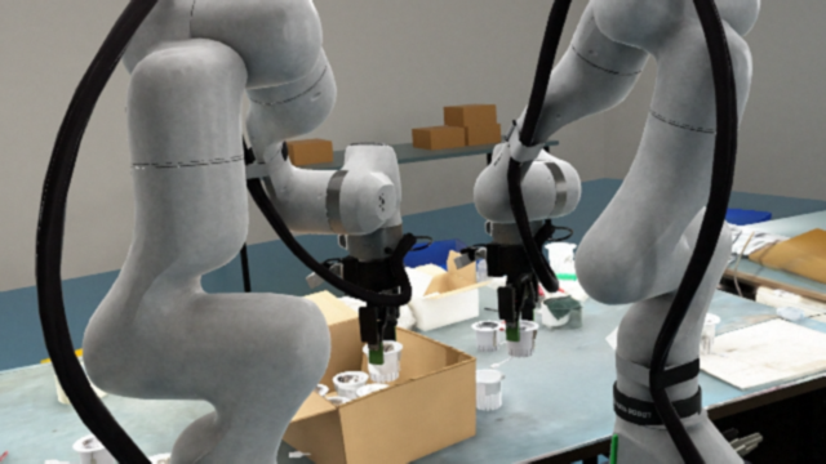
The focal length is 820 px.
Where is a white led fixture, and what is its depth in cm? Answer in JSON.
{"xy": [524, 347], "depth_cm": 145.0}
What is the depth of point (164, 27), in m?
0.83
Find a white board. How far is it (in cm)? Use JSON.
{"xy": [795, 344], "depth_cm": 165.1}
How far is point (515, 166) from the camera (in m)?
1.20
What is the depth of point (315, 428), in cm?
127.6
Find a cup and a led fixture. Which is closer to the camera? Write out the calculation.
Cup: at (564, 319), depth ≈ 184.6 cm
Led fixture: at (392, 351), depth ≈ 132.7 cm
Compare the depths: 132.7 < 184.6
Closer to the camera: led fixture
